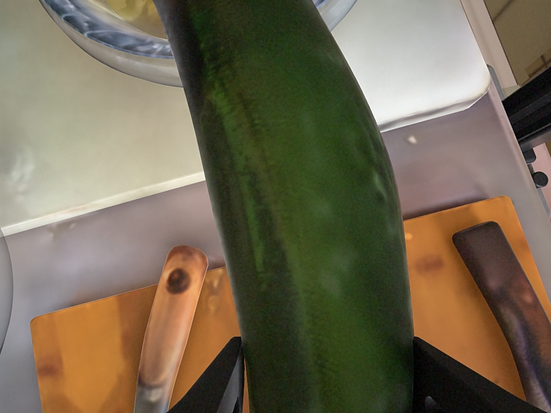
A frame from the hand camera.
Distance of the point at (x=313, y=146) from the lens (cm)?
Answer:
7.9 cm
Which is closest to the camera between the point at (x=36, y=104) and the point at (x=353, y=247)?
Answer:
the point at (x=353, y=247)
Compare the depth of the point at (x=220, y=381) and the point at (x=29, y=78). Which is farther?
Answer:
the point at (x=29, y=78)
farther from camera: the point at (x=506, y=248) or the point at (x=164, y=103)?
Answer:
the point at (x=164, y=103)
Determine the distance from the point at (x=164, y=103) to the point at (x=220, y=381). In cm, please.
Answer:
22.0 cm
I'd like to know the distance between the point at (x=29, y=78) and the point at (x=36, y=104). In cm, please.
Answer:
2.2 cm
